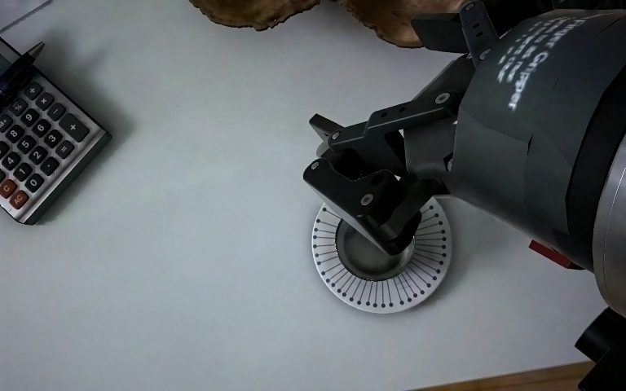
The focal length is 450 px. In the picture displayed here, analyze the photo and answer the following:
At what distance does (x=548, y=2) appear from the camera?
0.659 ft

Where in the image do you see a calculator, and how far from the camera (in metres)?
(39,112), 0.368 metres

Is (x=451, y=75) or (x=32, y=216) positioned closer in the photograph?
(x=451, y=75)

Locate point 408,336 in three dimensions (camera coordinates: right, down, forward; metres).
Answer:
(0.070, 0.102, 0.327)

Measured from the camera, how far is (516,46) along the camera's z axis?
13.4cm

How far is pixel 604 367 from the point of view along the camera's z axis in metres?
0.160

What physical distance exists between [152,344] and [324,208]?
0.554 ft

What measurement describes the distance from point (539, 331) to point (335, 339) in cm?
14.5

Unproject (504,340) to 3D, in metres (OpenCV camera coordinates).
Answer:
(0.136, 0.103, 0.320)

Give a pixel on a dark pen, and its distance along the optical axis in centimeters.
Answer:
[24, 66], 36.6 centimeters

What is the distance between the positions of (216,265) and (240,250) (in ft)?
0.073

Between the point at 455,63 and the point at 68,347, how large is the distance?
34.5 centimetres

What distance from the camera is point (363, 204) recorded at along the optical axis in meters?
0.168

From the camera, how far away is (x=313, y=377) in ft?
1.077

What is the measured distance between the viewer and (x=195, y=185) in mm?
362

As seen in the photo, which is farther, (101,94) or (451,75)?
(101,94)

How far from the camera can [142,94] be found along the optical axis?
0.380 metres

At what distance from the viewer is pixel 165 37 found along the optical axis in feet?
1.271

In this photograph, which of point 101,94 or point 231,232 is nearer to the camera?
point 231,232
